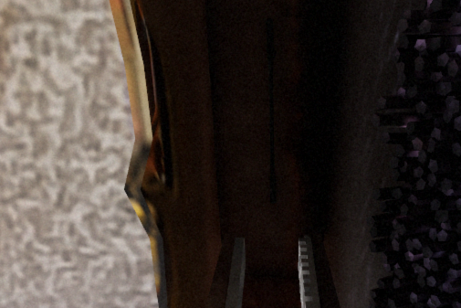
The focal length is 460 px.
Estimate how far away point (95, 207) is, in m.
0.323
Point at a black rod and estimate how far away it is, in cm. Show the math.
Location: (269, 53)
Endpoints: (270, 18), (274, 203)
Span in the image = √((274 - 270)² + (203 - 18)²) = 185 px
Real span ≈ 11.7 cm
Depth = focal length × real span / span in the image = 460 × 11.7 / 185 = 29.1 cm
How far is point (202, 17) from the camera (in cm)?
24.5
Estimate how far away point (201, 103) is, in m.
0.233
